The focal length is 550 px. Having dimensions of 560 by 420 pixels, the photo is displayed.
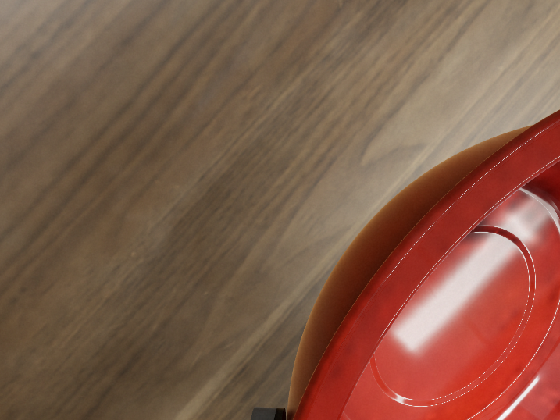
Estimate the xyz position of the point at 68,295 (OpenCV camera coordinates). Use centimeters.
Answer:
(-8.6, 3.5, 22.8)

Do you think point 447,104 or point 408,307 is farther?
point 447,104

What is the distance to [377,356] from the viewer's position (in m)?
0.163

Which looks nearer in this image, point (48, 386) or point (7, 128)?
point (7, 128)

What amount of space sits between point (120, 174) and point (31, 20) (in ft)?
0.200

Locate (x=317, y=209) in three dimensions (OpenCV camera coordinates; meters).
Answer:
(0.018, 0.000, 0.266)

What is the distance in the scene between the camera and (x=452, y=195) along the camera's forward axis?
87 mm

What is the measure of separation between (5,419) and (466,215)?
223mm

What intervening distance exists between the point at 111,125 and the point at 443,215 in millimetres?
160

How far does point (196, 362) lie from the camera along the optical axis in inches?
10.41

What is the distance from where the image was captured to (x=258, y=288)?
0.266 metres

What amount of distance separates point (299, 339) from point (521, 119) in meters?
0.174

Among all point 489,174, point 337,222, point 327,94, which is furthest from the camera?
point 337,222

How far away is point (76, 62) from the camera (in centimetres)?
20.3

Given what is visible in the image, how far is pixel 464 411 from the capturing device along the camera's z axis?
187mm

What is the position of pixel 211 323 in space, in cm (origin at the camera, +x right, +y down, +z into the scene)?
(-3.2, 5.4, 26.1)

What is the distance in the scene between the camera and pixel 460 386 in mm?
183

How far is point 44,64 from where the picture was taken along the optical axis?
0.199m

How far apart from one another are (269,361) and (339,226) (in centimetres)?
7.9

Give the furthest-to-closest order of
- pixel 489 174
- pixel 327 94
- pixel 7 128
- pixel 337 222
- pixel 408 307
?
1. pixel 337 222
2. pixel 327 94
3. pixel 7 128
4. pixel 408 307
5. pixel 489 174

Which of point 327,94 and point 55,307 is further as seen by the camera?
point 327,94

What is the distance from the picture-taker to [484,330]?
6.98 inches

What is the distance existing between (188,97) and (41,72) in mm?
53
